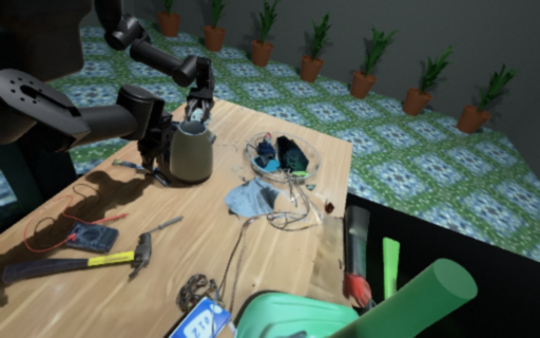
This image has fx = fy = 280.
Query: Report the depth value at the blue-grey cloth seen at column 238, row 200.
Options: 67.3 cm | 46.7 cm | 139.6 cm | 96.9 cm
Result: 96.9 cm
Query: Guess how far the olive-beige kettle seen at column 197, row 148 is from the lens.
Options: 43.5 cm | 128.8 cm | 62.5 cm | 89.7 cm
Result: 89.7 cm
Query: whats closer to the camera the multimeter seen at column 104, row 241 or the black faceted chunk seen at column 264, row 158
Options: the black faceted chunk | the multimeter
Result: the multimeter
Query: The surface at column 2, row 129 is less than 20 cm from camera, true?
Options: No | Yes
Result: No
